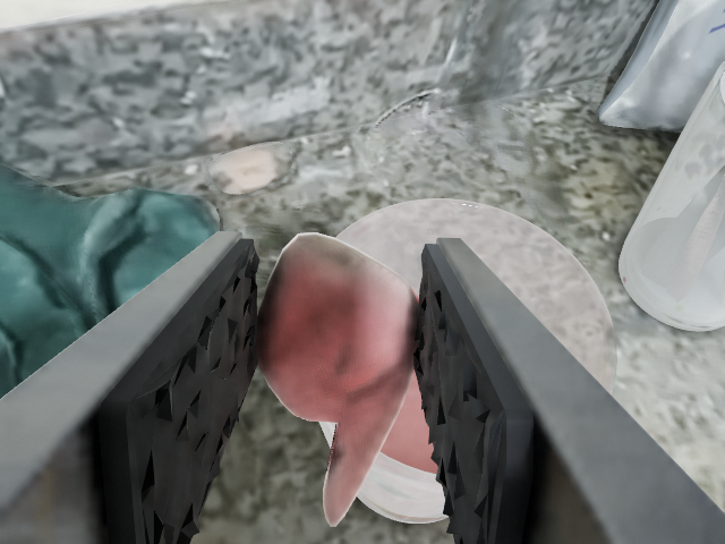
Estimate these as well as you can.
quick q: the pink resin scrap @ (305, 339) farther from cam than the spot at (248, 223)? no
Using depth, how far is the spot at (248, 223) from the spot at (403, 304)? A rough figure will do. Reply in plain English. Approximately 17cm.
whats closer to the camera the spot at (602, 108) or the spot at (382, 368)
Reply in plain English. Pretty sure it's the spot at (382, 368).
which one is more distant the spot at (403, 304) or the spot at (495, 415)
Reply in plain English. The farther one is the spot at (403, 304).
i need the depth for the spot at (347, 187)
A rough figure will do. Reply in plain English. I'd say 27cm.
